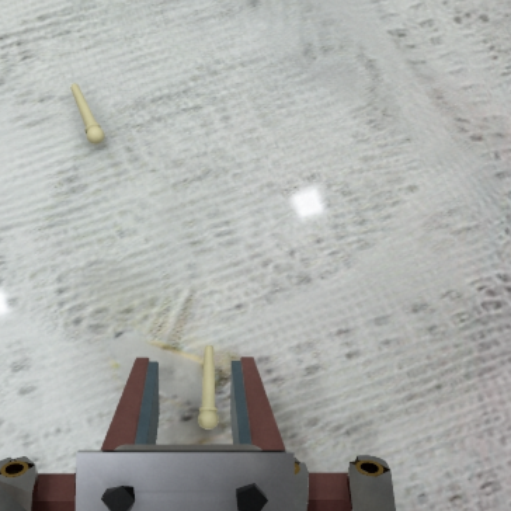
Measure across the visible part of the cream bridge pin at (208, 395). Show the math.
Actual span ~ 3.0 cm
Edge pixels: (208, 345), (208, 429)
Span in the image = 429 - 345 = 84 px
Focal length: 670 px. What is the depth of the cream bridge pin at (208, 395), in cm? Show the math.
Depth = focal length * actual span / span in the image = 670 * 3.0 / 84 = 23.9 cm
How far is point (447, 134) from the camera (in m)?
0.274
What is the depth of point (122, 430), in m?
0.171
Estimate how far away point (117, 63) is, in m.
0.283
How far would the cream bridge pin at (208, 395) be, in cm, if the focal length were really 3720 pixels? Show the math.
Depth = focal length * actual span / span in the image = 3720 * 3.0 / 84 = 132.9 cm
